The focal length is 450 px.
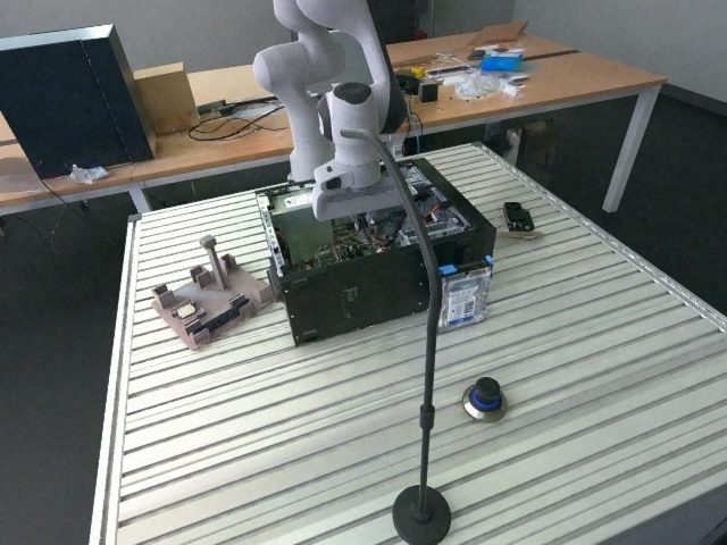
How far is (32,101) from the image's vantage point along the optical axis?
5.005 ft

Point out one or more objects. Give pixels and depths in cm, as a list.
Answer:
- carton (173, 109): 193.1 cm
- blue box (491, 60): 235.4 cm
- parts holder (209, 295): 103.1 cm

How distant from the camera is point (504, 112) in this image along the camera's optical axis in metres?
1.982

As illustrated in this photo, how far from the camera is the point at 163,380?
858 mm

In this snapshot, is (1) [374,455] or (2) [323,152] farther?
(2) [323,152]

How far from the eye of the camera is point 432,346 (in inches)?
15.79

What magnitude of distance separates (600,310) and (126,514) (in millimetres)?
935

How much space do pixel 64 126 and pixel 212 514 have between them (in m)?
1.547

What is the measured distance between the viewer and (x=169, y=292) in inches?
39.13

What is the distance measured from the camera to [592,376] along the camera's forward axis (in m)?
0.811

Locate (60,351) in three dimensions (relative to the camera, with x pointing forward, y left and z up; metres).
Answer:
(2.024, 1.375, -0.359)

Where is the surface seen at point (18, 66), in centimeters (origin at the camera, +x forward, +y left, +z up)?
(145.9, 112.9, 67.5)

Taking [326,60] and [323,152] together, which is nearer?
[326,60]

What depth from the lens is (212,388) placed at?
0.849m

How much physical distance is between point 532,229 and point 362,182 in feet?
1.767

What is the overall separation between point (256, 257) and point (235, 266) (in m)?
0.074

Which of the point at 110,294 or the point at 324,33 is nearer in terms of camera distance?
the point at 324,33

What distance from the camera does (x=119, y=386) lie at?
34.24 inches
